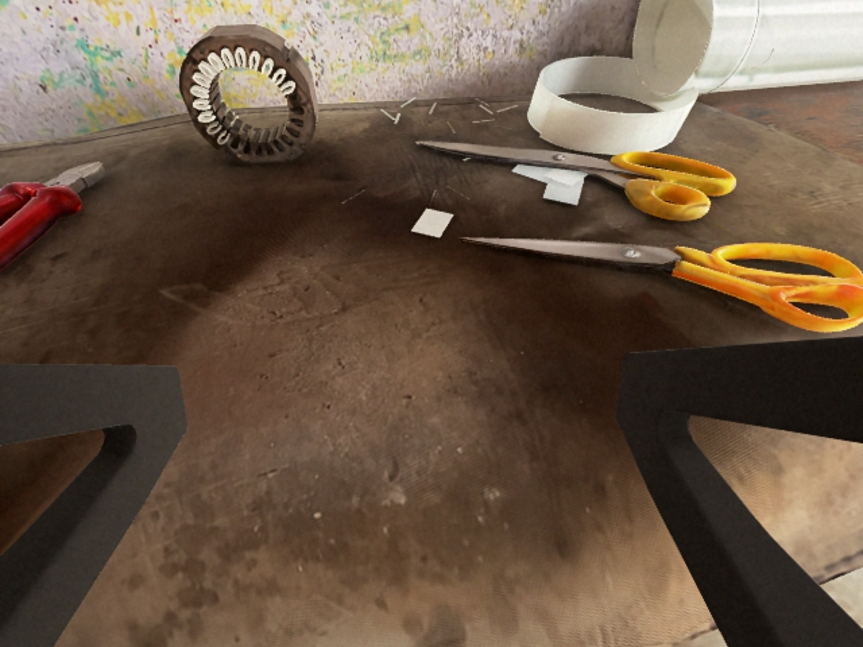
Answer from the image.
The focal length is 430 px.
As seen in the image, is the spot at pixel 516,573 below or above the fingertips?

below

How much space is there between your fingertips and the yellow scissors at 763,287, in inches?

roughly 10.4 inches

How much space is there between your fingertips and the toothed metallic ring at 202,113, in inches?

roughly 14.0 inches

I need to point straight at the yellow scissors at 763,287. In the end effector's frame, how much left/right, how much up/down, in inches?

8.0 inches right, then 0.4 inches down

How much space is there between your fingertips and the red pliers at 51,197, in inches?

roughly 14.5 inches

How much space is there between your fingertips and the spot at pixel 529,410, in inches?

roughly 5.7 inches

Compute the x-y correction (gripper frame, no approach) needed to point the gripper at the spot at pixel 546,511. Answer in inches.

2.5 inches right, then 4.4 inches down

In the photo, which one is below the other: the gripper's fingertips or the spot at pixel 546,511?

the spot at pixel 546,511

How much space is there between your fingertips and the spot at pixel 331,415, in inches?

roughly 5.5 inches

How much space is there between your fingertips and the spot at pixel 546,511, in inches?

roughly 6.5 inches

